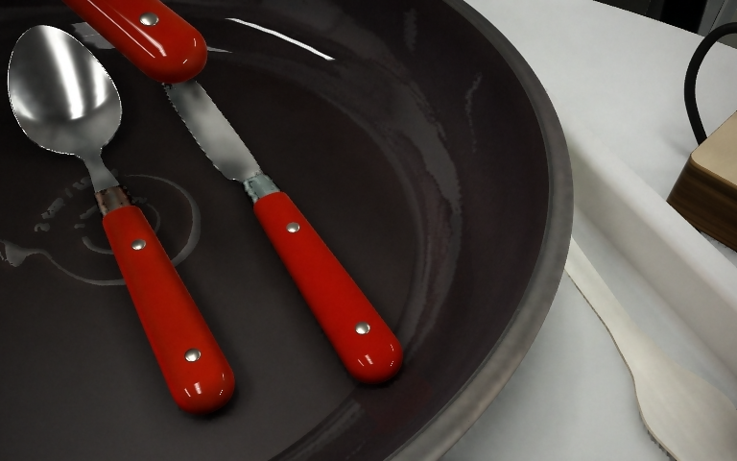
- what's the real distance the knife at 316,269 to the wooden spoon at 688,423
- 13.0 cm
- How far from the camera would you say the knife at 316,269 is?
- 23.8 cm
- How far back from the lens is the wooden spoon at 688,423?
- 22.2 cm
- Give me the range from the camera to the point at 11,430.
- 20.2 cm
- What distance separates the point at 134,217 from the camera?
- 24.8 cm
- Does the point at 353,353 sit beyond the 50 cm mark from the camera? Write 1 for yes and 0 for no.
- 0
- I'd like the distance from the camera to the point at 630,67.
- 38.0 cm
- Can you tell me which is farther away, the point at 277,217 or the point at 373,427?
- the point at 277,217
